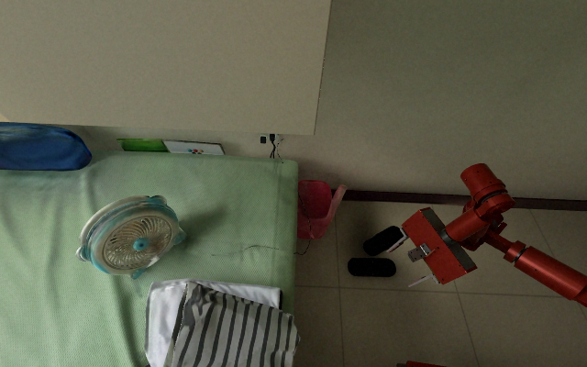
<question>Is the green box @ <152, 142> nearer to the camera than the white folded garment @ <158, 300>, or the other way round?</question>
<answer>white folded garment</answer>
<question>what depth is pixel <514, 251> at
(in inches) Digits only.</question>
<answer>25.4</answer>
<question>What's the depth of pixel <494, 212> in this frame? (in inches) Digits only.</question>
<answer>19.8</answer>
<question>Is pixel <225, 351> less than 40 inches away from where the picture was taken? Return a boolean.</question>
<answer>True</answer>
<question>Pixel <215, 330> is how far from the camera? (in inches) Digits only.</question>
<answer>26.2</answer>
